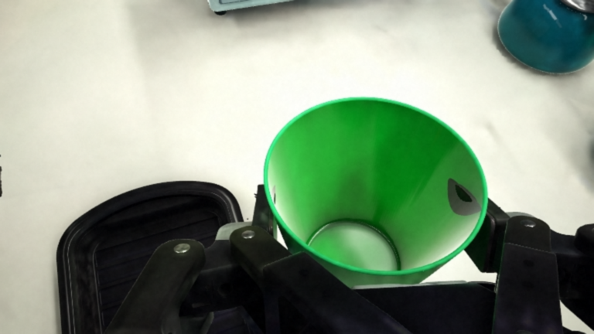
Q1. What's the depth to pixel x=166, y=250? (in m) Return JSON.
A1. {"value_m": 0.111}

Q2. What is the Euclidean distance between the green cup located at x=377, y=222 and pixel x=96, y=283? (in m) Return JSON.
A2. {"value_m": 0.262}

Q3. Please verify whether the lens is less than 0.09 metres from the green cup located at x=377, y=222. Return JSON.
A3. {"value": false}

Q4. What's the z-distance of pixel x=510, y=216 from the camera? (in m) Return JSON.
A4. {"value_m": 0.135}

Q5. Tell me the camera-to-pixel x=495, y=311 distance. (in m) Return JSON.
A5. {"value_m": 0.078}

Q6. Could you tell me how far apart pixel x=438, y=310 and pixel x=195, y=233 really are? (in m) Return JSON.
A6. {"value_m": 0.304}

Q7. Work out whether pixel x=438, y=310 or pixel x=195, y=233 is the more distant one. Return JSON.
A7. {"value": "pixel x=195, y=233"}

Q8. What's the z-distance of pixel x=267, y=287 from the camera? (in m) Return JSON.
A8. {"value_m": 0.097}

